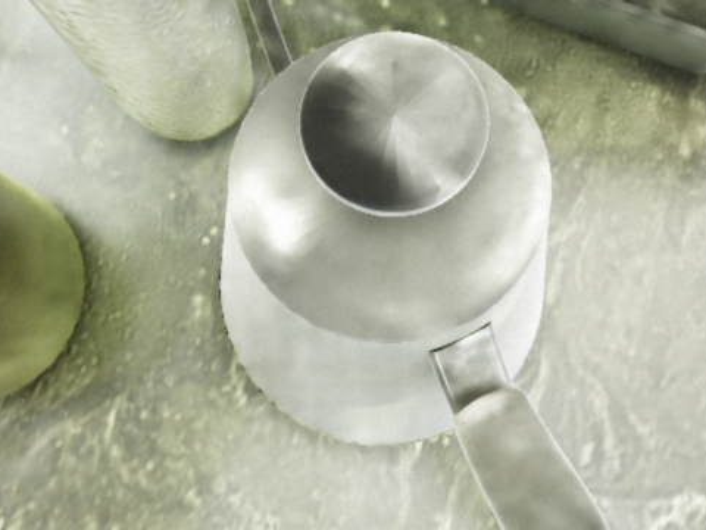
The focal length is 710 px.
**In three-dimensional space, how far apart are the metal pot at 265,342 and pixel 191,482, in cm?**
roughly 12.5 centimetres

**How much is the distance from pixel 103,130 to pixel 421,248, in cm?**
My estimate is 23.9 centimetres.

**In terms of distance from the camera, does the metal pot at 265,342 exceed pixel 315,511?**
No

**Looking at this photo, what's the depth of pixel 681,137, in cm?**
Around 35.1 centimetres.

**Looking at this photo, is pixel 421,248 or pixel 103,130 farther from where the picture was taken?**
Pixel 103,130 lies farther out.

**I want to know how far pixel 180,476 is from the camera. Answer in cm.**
Pixel 180,476 sits about 32.5 centimetres away.

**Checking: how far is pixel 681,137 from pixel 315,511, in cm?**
Straight line: 25.3 centimetres.

